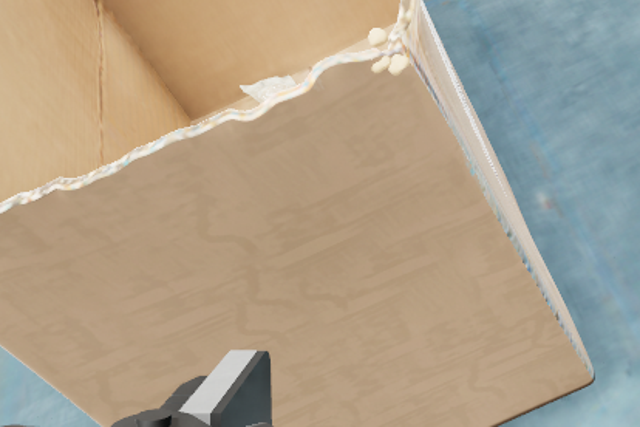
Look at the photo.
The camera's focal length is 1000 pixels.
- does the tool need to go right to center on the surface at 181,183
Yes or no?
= No
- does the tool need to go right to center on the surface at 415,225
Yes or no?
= No
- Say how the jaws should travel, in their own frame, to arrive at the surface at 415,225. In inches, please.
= left by 0.7; up by 0.9; forward by 2.1
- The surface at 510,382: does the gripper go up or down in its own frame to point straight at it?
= down
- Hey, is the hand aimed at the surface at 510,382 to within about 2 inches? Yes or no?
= Yes
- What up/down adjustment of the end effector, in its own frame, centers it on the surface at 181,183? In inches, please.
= up by 1.5
